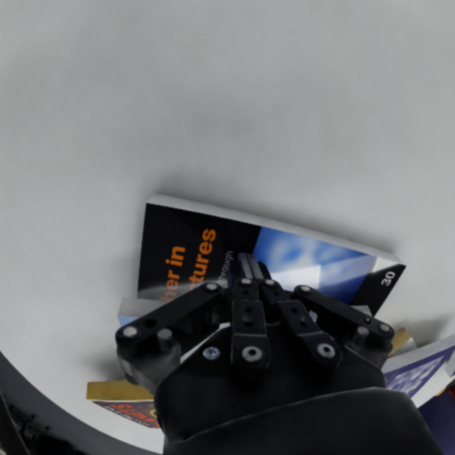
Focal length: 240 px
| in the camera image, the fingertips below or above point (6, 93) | Below. |
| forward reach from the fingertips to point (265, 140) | 18mm. |
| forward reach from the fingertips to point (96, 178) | 19mm. |
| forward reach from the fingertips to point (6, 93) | 15mm. |
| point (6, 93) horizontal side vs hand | Left. |
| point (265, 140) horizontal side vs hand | Right. |
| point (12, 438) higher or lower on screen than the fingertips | Lower. |
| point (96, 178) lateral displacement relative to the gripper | Left: 107mm. |
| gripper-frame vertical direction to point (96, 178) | Up. |
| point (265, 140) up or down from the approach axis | Up. |
